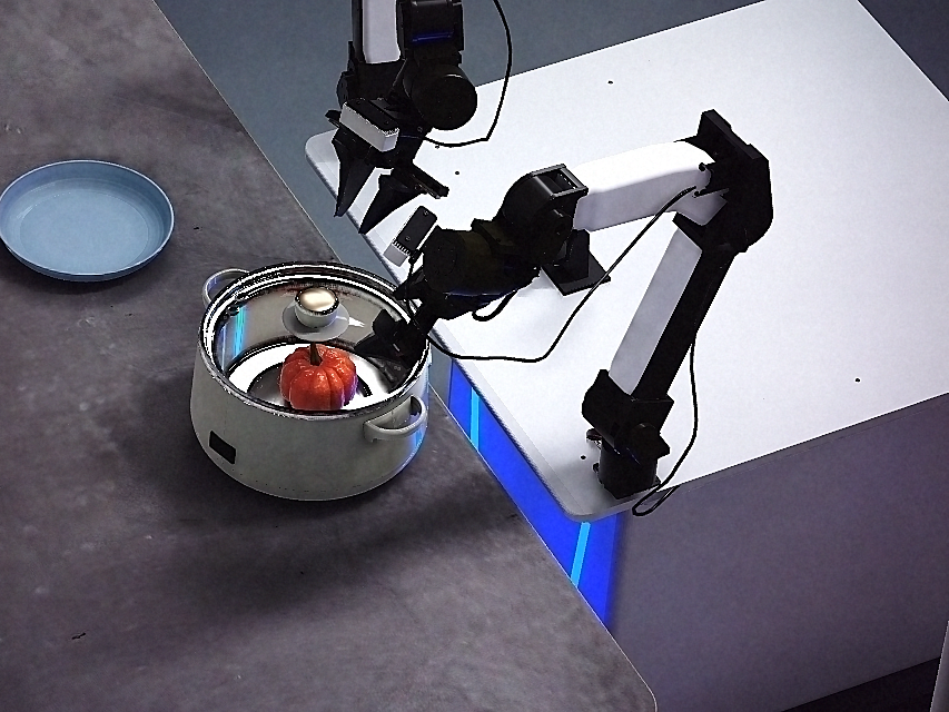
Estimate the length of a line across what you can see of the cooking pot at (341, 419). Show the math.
True size: about 25.7 cm
Edge pixels: (190, 409), (427, 426)
Size in pixels = sqrt((427 - 190)^2 + (426 - 409)^2) = 238 px
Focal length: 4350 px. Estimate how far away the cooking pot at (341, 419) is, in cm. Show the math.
Distance = focal length * true size / size in pixels = 4350 * 25.7 / 238 = 469.7 cm
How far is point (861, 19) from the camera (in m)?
5.147
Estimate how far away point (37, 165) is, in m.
4.905
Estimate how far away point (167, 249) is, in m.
4.809
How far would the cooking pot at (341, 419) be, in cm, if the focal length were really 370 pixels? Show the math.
Distance = focal length * true size / size in pixels = 370 * 25.7 / 238 = 40.0 cm
